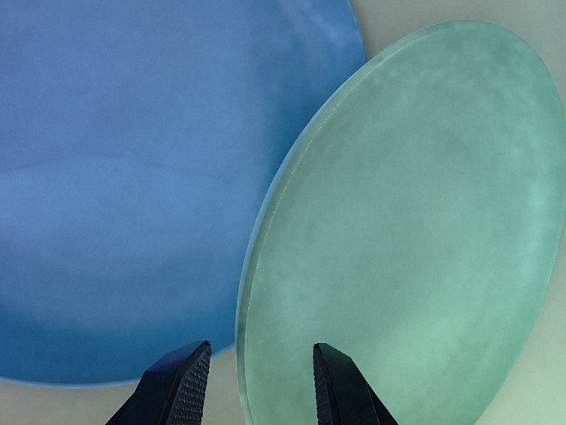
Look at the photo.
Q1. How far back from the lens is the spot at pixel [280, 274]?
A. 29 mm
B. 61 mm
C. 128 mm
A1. C

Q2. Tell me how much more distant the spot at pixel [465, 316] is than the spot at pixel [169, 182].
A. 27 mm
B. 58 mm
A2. B

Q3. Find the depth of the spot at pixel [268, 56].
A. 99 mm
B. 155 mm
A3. B

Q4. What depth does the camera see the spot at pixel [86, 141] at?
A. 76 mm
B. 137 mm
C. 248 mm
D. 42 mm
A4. B

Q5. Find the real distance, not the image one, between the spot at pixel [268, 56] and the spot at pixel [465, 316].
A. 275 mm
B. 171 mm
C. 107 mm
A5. B

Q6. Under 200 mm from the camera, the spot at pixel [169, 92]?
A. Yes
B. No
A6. A

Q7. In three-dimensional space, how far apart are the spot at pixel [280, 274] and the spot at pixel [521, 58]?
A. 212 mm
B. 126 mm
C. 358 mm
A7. B

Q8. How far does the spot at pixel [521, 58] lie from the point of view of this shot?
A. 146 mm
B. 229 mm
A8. A

